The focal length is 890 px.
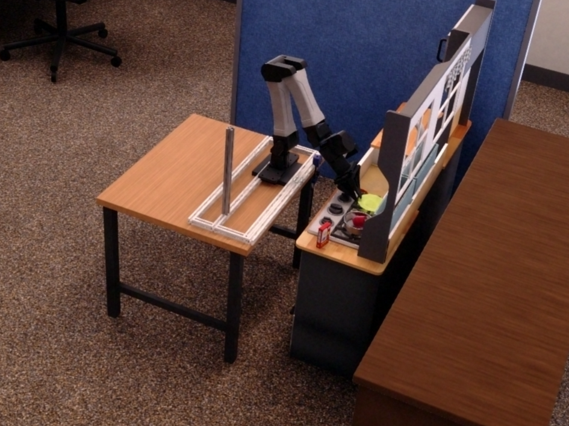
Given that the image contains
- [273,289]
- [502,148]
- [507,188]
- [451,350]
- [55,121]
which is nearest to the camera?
[451,350]

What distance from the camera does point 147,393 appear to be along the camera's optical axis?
9.696 ft

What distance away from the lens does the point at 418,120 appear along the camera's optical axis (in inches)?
101.05

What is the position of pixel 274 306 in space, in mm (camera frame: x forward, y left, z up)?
(3357, 36, -353)

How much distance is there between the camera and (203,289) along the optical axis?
3.40 m

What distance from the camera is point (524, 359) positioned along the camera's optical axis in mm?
2261

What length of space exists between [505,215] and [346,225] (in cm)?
49.5

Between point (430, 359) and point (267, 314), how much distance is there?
1.17m

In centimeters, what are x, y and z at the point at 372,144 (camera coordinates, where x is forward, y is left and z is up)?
(334.6, -33.0, 25.7)

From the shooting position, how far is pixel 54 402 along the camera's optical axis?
9.483 ft

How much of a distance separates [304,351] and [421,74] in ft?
4.08

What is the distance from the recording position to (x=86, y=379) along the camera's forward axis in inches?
117.40

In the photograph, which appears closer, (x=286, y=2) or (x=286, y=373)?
(x=286, y=373)

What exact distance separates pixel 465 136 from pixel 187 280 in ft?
4.17

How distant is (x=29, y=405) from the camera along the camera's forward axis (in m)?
2.87

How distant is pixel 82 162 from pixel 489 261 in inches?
84.02

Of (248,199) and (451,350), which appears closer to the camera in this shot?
(451,350)

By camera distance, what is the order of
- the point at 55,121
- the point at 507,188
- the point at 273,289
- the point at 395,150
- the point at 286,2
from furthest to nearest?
the point at 55,121
the point at 286,2
the point at 273,289
the point at 507,188
the point at 395,150

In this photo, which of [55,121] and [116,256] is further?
[55,121]

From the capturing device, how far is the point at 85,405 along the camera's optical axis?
9.479ft

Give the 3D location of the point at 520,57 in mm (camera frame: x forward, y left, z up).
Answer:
(3371, -893, 589)

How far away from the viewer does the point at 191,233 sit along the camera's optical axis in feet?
9.28

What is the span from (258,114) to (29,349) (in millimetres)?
1530
